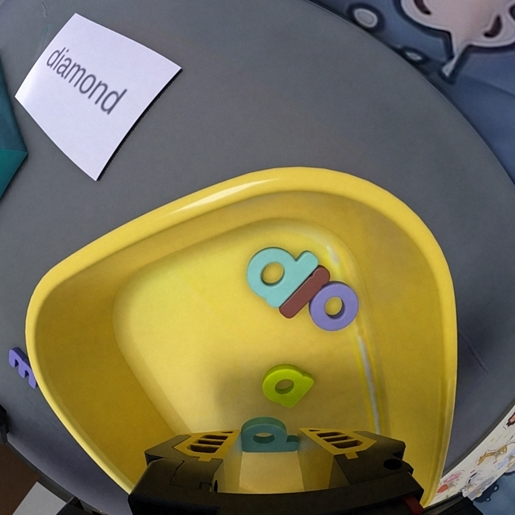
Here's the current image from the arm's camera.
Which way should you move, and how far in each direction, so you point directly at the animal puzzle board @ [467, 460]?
Right 8.5 inches and down 4.5 inches

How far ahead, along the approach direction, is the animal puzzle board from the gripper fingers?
1.8 inches

